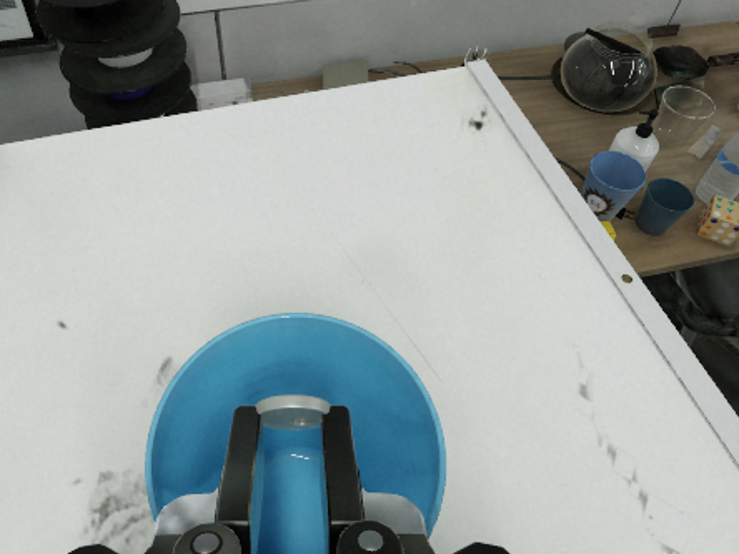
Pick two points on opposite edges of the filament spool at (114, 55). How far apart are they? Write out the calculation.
True span ≈ 19.6 cm
Edges: (66, 76), (177, 28)
Apparent span = √((177 − 66)² + (76 − 28)²) = 121 px
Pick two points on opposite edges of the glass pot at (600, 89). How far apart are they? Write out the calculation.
True span ≈ 18.9 cm
Edges: (609, 22), (609, 111)
Apparent span = 111 − 22 = 89 px
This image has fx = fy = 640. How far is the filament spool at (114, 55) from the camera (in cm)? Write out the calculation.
Depth = focal length × true span / apparent span = 640 × 19.6 / 121 = 103.7 cm
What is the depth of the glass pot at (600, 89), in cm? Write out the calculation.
Depth = focal length × true span / apparent span = 640 × 18.9 / 89 = 135.9 cm
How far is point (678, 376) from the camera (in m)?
0.266
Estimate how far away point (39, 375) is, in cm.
26.9
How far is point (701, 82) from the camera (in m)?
1.427
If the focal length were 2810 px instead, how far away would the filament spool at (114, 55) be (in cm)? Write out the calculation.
Depth = focal length × true span / apparent span = 2810 × 19.6 / 121 = 455.2 cm
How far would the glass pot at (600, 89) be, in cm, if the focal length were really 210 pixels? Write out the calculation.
Depth = focal length × true span / apparent span = 210 × 18.9 / 89 = 44.6 cm
